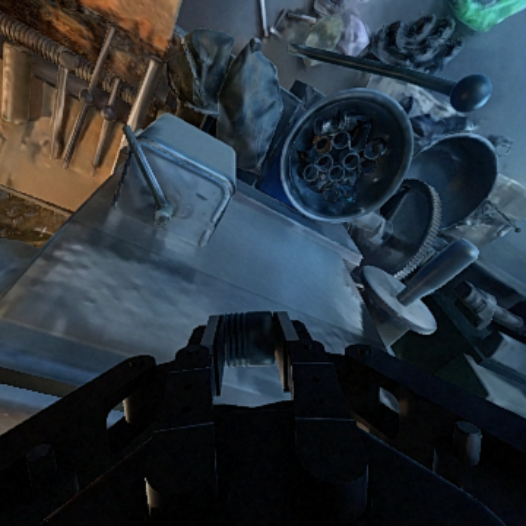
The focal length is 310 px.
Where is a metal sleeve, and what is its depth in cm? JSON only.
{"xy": [257, 344], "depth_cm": 15.0}
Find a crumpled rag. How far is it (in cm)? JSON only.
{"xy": [257, 113], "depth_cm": 41.5}
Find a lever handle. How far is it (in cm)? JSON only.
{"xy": [475, 85], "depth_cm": 36.0}
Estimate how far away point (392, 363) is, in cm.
9.7
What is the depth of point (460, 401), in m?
0.077
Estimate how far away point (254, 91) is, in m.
0.396
